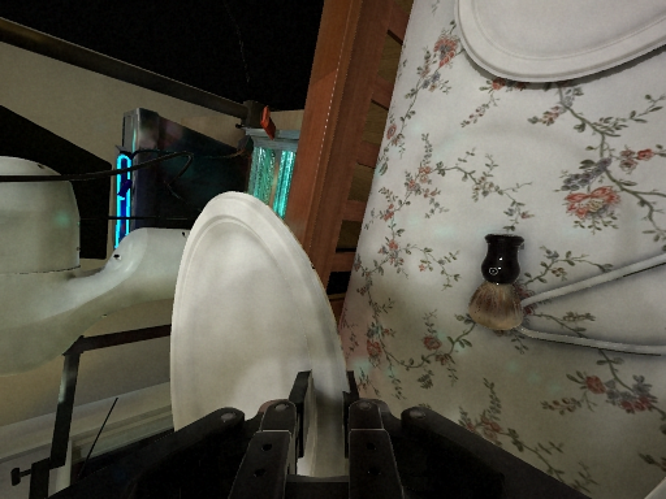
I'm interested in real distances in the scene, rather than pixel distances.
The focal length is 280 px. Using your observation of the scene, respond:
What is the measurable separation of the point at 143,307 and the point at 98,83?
1123 mm

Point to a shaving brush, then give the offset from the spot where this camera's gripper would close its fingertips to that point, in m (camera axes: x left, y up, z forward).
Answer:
(494, 312), offset (-0.175, 0.009, 0.145)

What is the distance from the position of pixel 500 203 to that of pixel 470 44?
18.4 centimetres

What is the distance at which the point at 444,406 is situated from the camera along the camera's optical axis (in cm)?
36.8

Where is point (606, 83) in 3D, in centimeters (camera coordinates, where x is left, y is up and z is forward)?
(-25.3, 15.3, 25.5)

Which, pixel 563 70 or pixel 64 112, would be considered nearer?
pixel 563 70

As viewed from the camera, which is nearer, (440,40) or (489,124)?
(489,124)

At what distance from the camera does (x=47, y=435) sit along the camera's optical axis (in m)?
0.880

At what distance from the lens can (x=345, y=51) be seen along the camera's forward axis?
0.356 meters

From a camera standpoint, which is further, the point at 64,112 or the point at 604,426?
the point at 64,112

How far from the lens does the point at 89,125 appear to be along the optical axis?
4.162 ft

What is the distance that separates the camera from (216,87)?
1.494 metres

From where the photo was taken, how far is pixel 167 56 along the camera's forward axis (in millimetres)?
1323

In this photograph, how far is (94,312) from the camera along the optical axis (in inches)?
13.79

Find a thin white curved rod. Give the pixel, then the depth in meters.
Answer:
(576, 287), 0.267 meters

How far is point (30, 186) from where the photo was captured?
11.94 inches

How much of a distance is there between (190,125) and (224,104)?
27.92 inches

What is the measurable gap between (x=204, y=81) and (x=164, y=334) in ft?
4.436

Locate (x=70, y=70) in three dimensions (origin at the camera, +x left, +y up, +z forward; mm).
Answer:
(1108, 756, 1169)
